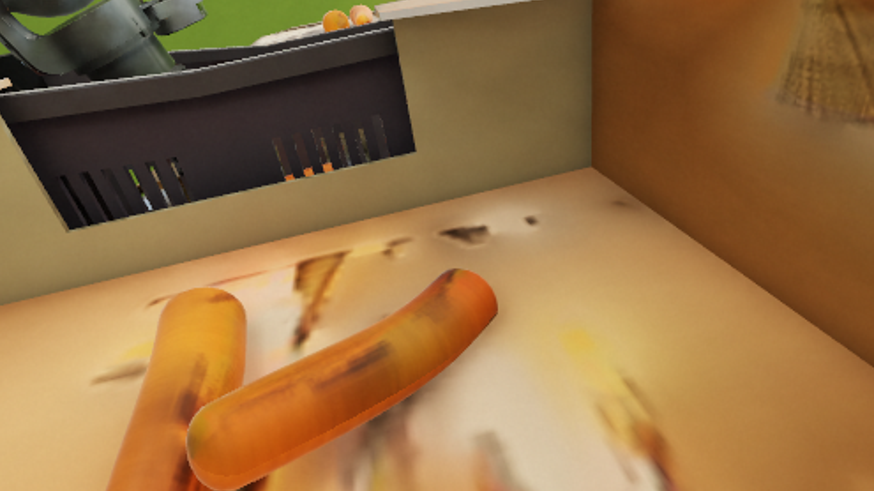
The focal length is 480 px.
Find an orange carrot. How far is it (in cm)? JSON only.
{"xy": [452, 306], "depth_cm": 19.9}
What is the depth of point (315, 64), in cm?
29.3
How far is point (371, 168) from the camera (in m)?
0.309
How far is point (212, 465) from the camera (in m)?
0.131
